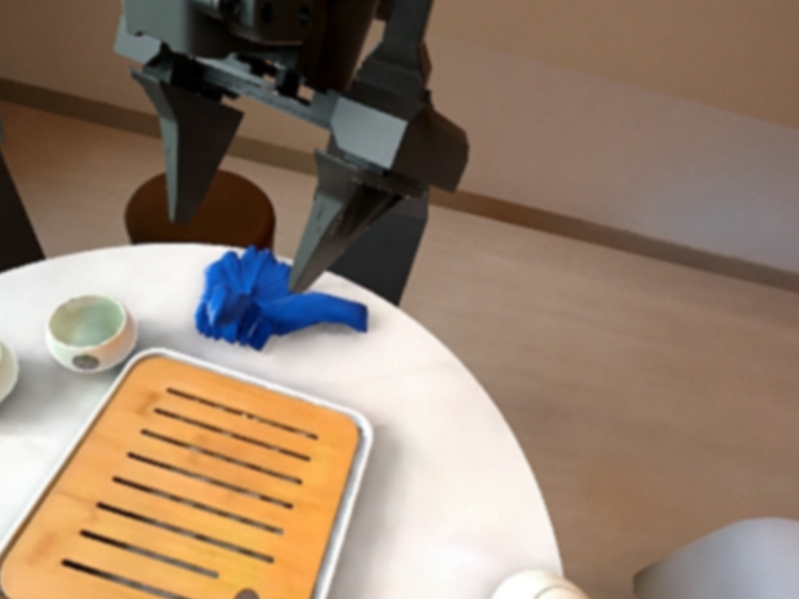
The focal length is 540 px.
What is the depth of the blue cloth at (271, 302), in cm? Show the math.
True size ≈ 15.7 cm
Edges: (203, 287), (366, 323)
Size in pixels = sqrt((366 - 203)^2 + (323 - 287)^2) = 167 px
Distance = focal length * true size / size in pixels = 540 * 15.7 / 167 = 50.8 cm
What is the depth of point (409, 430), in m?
0.470
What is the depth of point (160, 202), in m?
1.077
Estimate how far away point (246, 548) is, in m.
0.364
